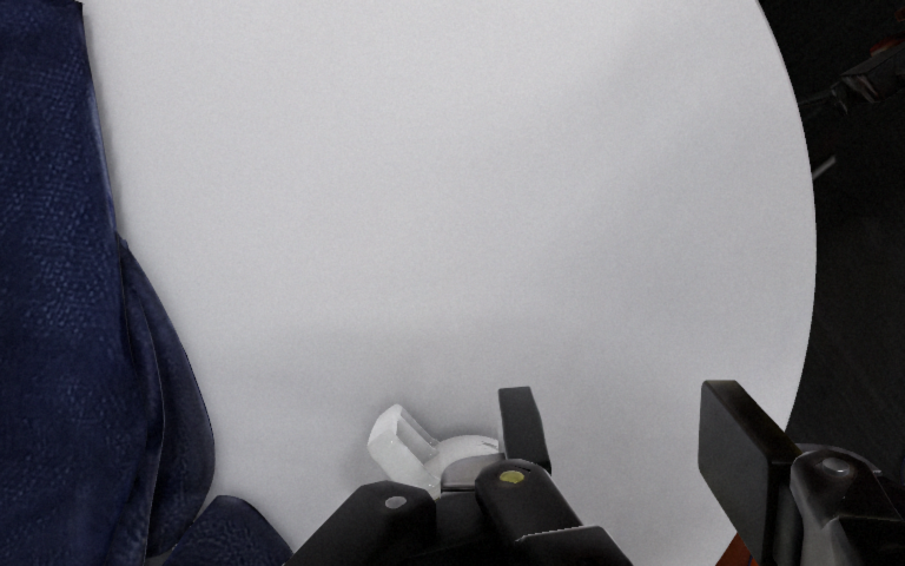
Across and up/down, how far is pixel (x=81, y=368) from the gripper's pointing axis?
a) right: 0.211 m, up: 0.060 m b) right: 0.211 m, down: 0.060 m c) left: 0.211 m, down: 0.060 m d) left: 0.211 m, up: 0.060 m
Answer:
c
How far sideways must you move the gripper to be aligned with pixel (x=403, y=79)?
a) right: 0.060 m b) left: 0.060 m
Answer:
b
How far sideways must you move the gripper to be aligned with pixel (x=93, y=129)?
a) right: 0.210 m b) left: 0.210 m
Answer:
b
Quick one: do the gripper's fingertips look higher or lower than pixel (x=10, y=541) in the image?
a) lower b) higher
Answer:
b
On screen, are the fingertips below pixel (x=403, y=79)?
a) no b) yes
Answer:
b
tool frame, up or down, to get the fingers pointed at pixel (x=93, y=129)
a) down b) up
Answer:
b
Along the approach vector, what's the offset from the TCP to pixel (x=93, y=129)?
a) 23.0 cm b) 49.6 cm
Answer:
a
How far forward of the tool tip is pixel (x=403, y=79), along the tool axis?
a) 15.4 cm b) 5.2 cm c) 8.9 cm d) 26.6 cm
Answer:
d
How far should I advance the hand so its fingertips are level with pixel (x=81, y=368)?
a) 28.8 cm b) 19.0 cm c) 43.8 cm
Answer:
b
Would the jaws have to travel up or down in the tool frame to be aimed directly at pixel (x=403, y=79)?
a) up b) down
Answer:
a
